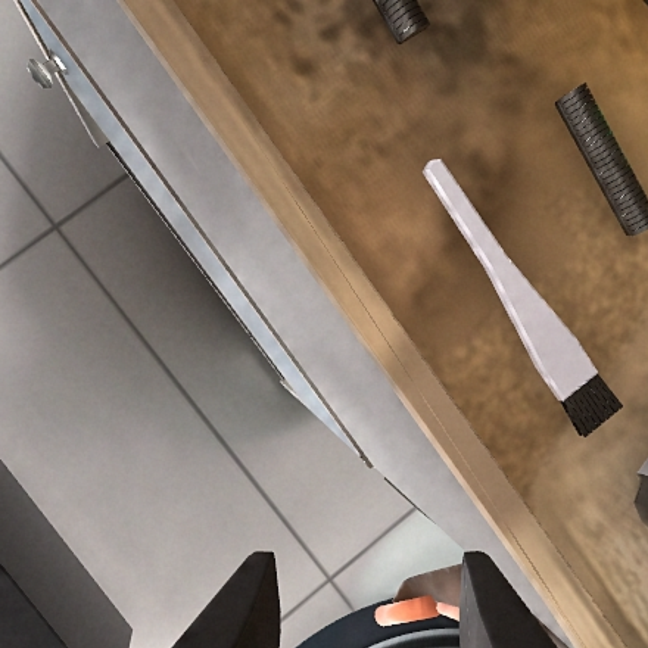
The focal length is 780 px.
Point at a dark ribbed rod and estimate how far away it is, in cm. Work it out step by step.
Position in the image: (592, 134)
Edge pixels: (569, 92), (645, 230)
Size in the image = √((645 − 569)² + (230 − 92)²) = 158 px
Physical size ≈ 3.6 cm
Distance = focal length × physical size / size in the image = 780 × 3.6 / 158 = 17.8 cm
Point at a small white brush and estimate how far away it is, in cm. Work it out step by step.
Position in the image: (566, 379)
Edge pixels: (425, 166), (602, 422)
Size in the image = √((602 − 425)² + (422 − 166)²) = 311 px
Physical size ≈ 7.3 cm
Distance = focal length × physical size / size in the image = 780 × 7.3 / 311 = 18.3 cm
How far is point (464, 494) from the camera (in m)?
0.203
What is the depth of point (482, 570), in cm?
9.7
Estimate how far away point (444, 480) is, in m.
0.222
